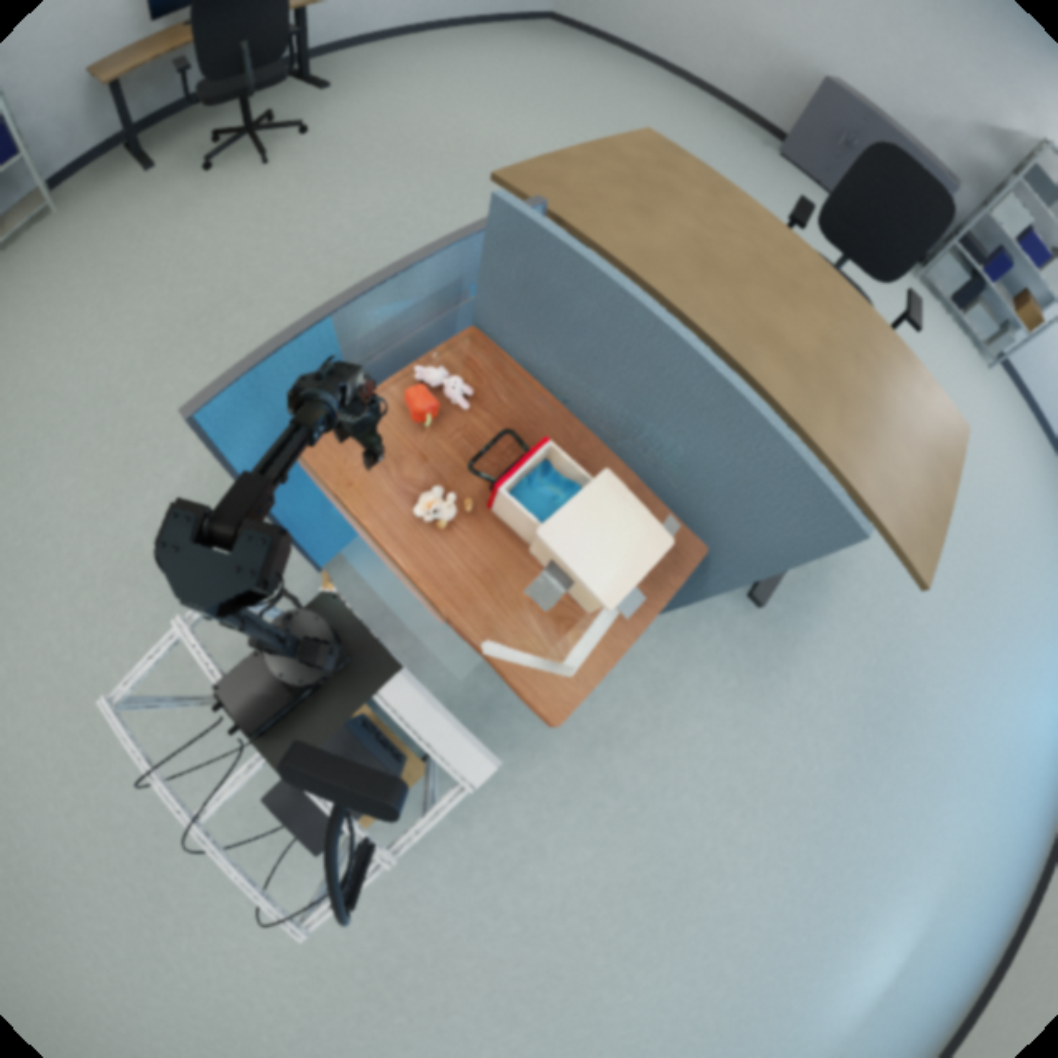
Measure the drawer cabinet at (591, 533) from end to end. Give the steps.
Real size ≈ 14.9 cm
Edge pixels: (564, 504), (637, 582)
Apparent size = √((637 - 564)² + (582 - 504)²) = 107 px
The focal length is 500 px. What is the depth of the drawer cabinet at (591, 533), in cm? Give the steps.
Distance = focal length × real size / apparent size = 500 × 14.9 / 107 = 69.6 cm
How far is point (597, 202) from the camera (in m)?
1.057
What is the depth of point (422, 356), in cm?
83.3
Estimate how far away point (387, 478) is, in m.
0.755
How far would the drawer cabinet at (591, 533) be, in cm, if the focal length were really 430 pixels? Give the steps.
Distance = focal length × real size / apparent size = 430 × 14.9 / 107 = 59.9 cm
